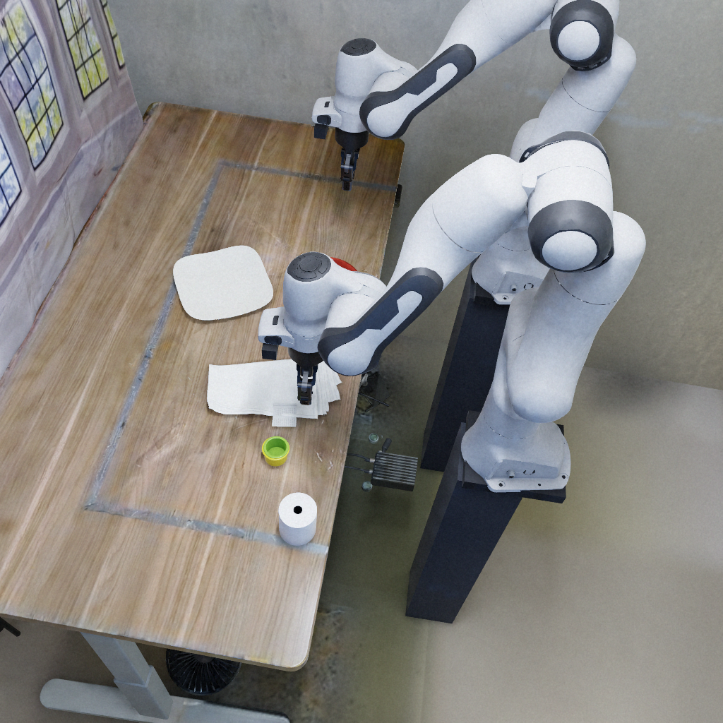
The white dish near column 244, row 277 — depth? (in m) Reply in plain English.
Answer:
Somewhere near 1.77 m.
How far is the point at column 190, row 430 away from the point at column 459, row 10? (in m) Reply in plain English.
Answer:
Estimated: 1.21 m.
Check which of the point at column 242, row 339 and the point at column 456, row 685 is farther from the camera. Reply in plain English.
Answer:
It's the point at column 456, row 685.
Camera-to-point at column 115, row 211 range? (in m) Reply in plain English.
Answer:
It's roughly 1.87 m from the lens.
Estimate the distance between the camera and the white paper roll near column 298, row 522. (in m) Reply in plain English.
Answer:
Roughly 1.32 m.
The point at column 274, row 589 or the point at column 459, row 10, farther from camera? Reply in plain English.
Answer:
It would be the point at column 459, row 10.
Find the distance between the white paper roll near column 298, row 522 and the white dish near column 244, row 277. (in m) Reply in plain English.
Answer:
approx 0.68 m
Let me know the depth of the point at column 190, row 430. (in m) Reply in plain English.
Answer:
I'd say 1.51 m.
